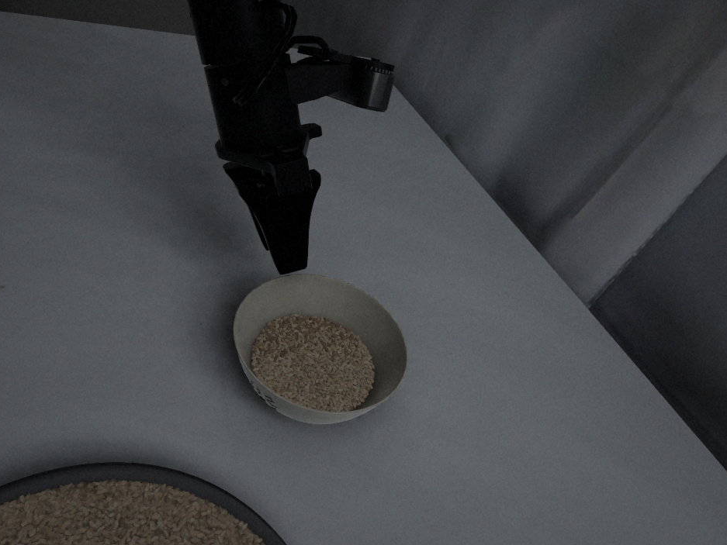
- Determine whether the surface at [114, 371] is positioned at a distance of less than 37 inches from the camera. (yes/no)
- Yes.
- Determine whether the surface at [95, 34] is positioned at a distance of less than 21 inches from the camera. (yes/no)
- No.
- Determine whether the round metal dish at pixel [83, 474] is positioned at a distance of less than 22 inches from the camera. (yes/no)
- Yes.
